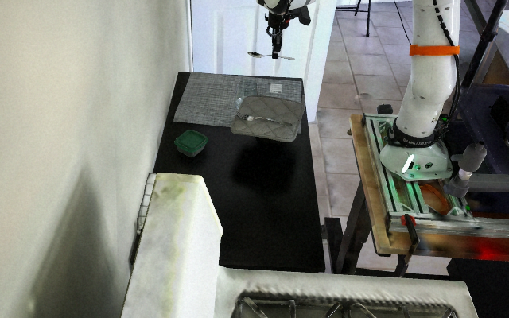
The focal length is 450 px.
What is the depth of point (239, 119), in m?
1.418
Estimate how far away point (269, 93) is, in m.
1.721
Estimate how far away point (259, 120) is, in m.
1.405
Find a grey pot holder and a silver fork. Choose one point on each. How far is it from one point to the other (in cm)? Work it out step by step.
Grey pot holder: at (250, 104), depth ≈ 147.1 cm
Silver fork: at (249, 118), depth ≈ 141.2 cm
Gap in the image plane ≈ 5.0 cm
Depth gap = 147.1 − 141.2 = 5.9 cm
Total distance = √(gap in the image plane² + depth gap²) = √(5.0² + 5.9²) = 7.7 cm
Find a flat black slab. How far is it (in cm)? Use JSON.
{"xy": [500, 103], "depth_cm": 146.1}
